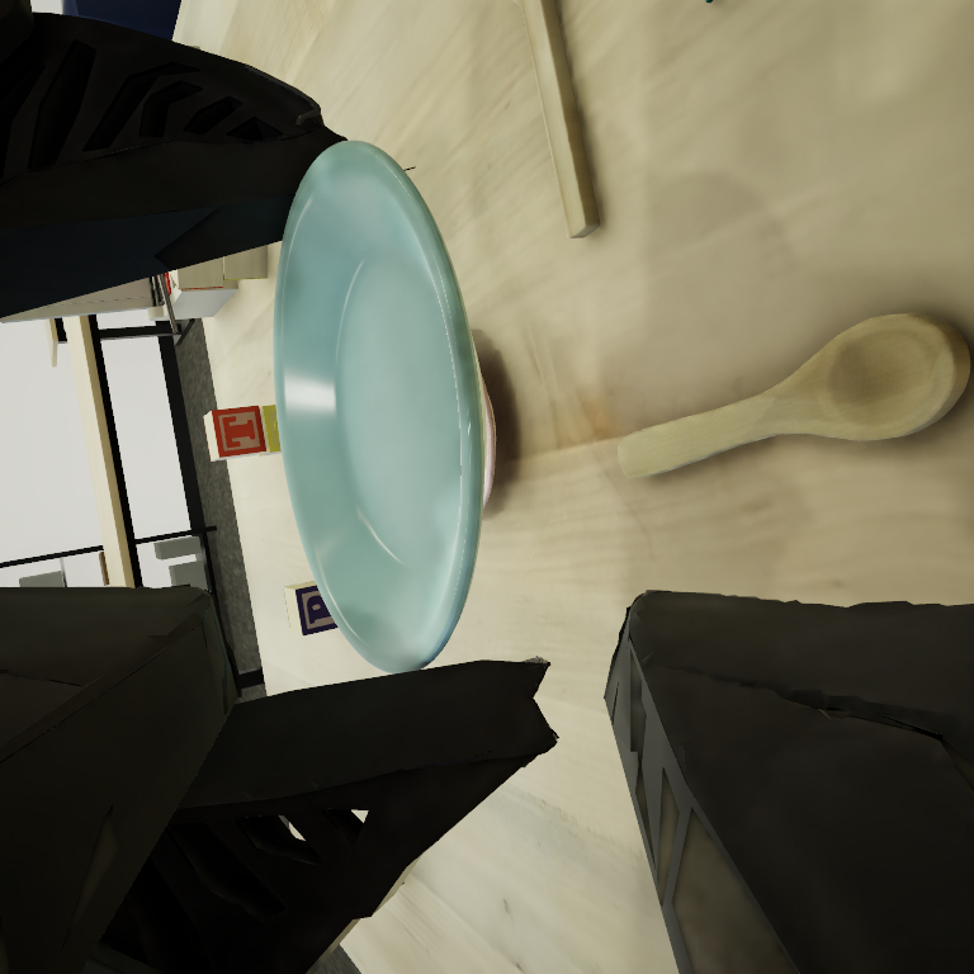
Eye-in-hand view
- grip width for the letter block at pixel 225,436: 37 mm
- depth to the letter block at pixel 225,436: 538 mm
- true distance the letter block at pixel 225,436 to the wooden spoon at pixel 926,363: 441 mm
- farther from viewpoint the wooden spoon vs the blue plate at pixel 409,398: the wooden spoon
